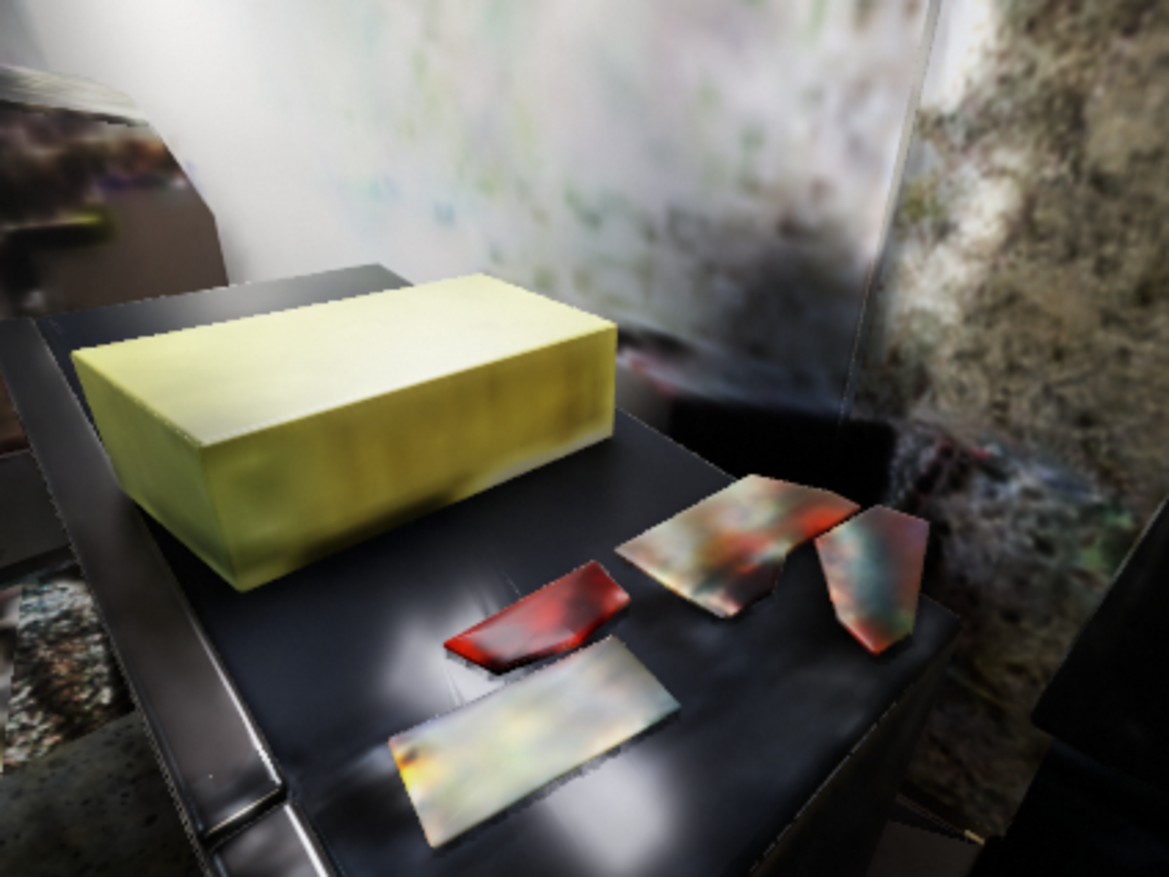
Tell me how long the packet at (497, 759) is, end to end.
(A) 5.6 in
(B) 1.5 in
(C) 11.1 in
(D) 2.9 in
=> (D)
Now find how far the yellow box at (310, 404) is from the packet at (497, 759).
(A) 10.8 in
(B) 2.4 in
(C) 5.1 in
(D) 1.1 in
=> (C)
